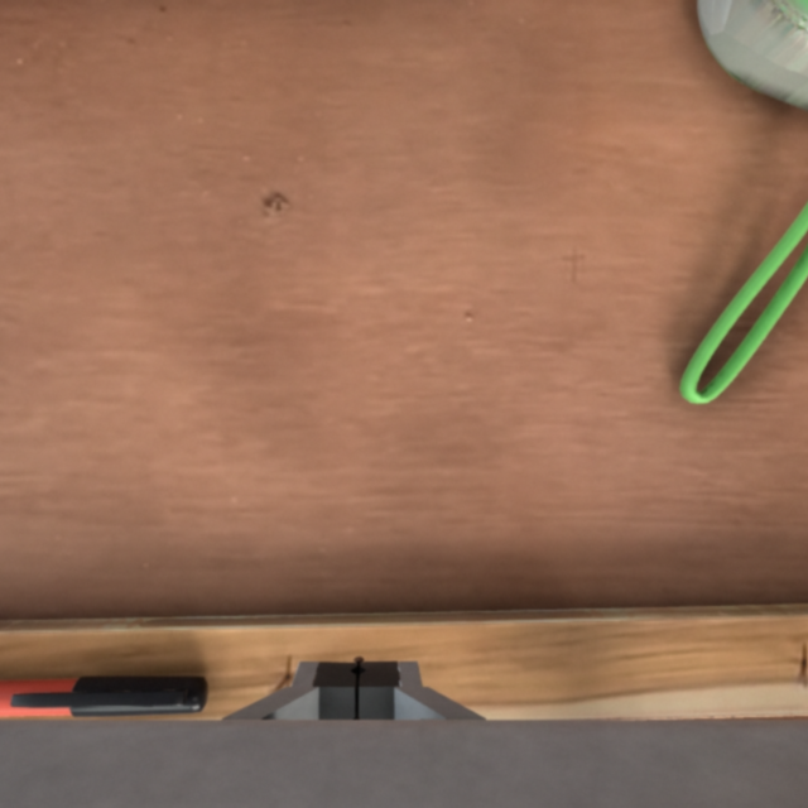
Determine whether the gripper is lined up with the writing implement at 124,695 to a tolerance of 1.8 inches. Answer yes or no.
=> no
